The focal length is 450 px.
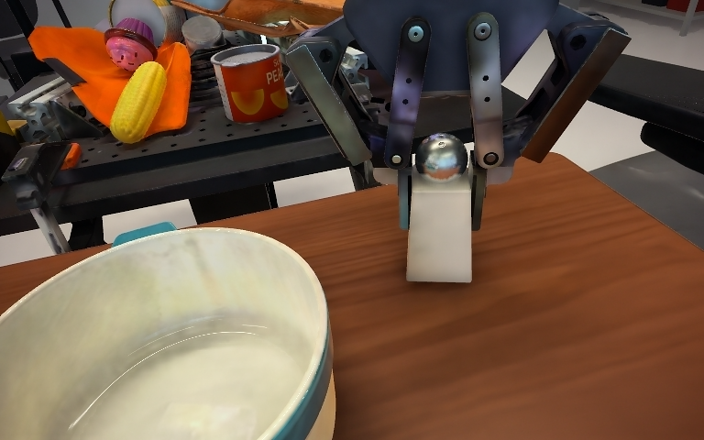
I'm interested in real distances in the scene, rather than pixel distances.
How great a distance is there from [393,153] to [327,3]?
345mm

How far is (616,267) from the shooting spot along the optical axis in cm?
24.9

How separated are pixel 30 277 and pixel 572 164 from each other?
38.2 centimetres

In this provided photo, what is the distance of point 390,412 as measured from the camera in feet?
0.62

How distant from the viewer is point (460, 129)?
41.8cm

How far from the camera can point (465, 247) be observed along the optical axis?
23.5cm

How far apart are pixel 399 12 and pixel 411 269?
0.13m

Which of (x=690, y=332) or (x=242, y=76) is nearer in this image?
(x=690, y=332)

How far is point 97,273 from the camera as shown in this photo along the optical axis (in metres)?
0.20

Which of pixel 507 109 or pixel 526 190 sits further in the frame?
pixel 507 109

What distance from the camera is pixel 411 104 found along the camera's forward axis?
0.19 metres

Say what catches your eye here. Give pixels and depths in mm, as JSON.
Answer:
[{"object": "salt cellar", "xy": [438, 217], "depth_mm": 228}, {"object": "yellow corn", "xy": [130, 104], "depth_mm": 408}, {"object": "cupcake", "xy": [133, 33], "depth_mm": 448}, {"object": "clamp", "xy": [31, 178], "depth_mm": 324}]

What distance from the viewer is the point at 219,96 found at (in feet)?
1.65

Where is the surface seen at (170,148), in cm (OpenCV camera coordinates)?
(-16.2, -6.4, 40.5)

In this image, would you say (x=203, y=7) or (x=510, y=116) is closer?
(x=510, y=116)

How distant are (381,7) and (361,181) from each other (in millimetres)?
246

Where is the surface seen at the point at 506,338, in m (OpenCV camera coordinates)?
(0.074, 0.057, 0.216)

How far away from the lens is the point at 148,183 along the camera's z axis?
0.38 metres
